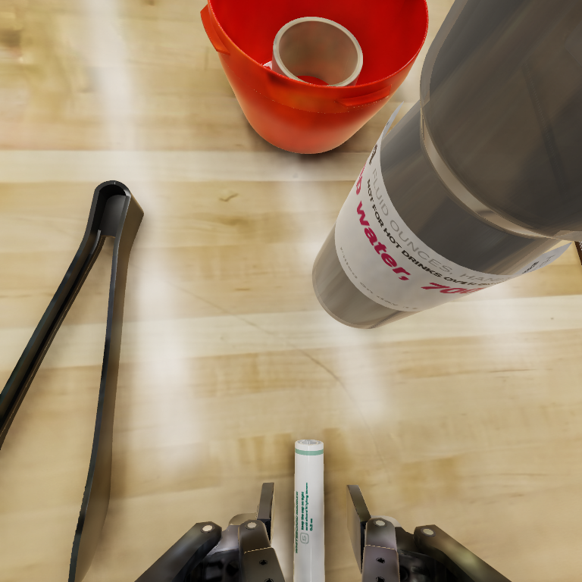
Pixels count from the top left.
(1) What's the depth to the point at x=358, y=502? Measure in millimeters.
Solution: 159 millimeters
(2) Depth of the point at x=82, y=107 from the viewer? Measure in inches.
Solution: 9.7 inches
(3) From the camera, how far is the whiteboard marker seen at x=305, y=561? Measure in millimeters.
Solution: 176 millimeters
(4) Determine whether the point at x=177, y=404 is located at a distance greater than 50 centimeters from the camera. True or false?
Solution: false
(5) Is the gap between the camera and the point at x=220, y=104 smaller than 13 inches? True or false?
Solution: true
